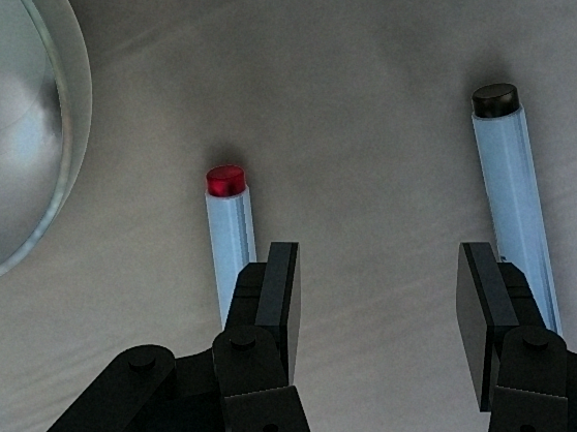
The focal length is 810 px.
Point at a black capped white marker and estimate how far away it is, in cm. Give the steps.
Position in the image: (512, 134)
Edges: (492, 218), (540, 208)
Apparent size = √((540 - 492)² + (218 - 208)²) = 49 px
True size ≈ 1.4 cm
Depth = focal length × true size / apparent size = 810 × 1.4 / 49 = 23.1 cm
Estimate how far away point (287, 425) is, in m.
0.130
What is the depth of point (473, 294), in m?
0.181
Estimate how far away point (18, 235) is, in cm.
22.4
